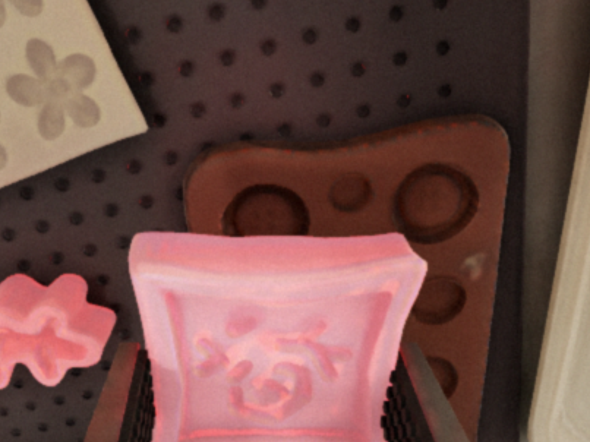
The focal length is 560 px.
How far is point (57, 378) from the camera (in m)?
0.202
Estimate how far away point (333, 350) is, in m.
0.132
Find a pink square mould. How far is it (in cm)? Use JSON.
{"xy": [267, 387], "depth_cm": 13.7}
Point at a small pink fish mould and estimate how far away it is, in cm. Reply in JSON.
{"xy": [32, 312], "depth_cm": 19.1}
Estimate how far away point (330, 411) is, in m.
0.140
